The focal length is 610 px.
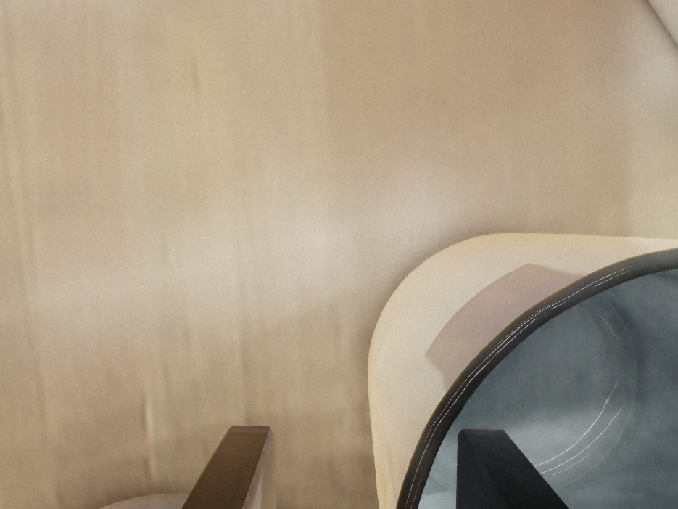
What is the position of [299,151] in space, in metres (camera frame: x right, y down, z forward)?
(-0.010, -0.027, 0.158)

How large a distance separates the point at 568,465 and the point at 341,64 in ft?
0.384

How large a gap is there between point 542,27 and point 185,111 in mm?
94

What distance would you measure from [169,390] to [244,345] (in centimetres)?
2.4

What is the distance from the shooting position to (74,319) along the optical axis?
0.529 feet

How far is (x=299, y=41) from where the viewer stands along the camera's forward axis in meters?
0.157

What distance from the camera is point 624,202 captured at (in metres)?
0.159

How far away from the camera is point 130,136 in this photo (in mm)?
158

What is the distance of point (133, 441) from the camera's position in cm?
16.3

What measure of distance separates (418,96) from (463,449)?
0.328 ft

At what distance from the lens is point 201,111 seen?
158 millimetres

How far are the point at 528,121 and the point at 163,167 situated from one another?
96 millimetres

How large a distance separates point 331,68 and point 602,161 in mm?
75

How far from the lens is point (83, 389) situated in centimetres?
16.3

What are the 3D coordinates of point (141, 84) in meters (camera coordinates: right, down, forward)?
(-0.051, -0.044, 0.157)

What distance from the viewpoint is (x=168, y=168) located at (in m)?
0.159

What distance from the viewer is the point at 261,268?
160 mm

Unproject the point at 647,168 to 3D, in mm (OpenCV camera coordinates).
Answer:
(81, -22, 159)
